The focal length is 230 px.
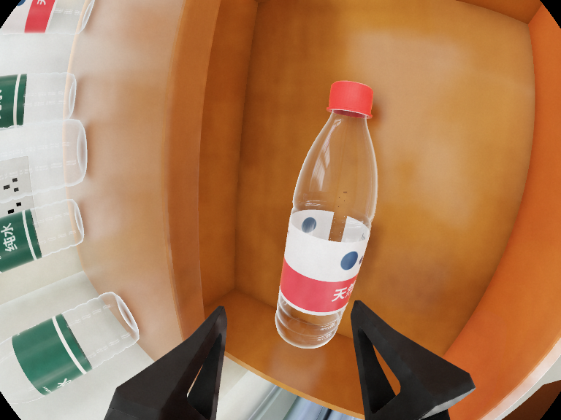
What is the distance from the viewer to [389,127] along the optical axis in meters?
0.163

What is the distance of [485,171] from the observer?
0.427 ft

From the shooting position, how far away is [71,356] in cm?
10.7

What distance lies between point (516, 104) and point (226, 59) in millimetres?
261

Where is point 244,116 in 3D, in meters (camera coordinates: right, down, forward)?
(-0.038, -0.099, 0.227)

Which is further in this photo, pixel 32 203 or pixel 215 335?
pixel 32 203

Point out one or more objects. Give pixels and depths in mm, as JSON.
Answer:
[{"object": "green label water bottle", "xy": [29, 229], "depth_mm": 144}, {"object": "clear water bottle", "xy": [36, 152], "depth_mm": 104}]

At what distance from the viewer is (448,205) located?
152mm

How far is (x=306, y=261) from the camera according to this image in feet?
0.513

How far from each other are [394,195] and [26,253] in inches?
15.15

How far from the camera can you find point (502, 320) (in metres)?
0.097

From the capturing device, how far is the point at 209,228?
229mm

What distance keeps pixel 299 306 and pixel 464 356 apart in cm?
16.4

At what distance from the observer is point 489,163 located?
12.7 cm

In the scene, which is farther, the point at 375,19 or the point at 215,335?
the point at 375,19

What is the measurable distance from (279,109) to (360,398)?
281mm

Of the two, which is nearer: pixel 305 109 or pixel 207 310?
pixel 305 109

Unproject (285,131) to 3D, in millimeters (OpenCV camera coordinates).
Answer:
(5, -74, 209)
